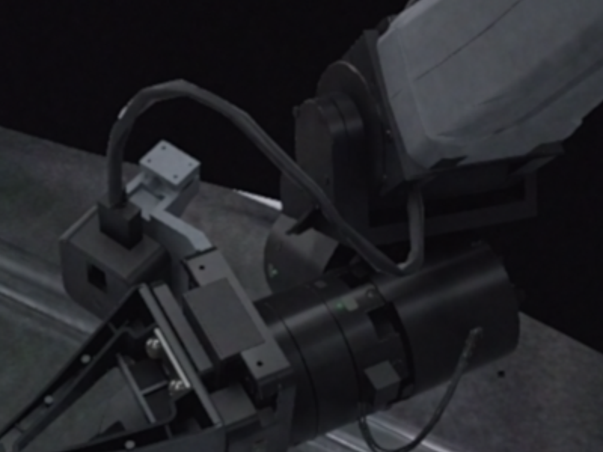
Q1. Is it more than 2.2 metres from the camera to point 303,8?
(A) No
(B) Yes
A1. A

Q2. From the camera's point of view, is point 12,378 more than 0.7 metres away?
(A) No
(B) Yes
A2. B

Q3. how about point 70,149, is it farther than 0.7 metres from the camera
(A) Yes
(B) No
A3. A

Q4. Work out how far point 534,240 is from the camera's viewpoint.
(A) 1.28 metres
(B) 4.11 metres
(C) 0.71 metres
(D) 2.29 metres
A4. A

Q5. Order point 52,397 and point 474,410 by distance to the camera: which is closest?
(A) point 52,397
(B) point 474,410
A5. A

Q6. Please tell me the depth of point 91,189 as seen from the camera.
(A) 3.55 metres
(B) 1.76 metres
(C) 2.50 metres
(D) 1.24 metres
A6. B

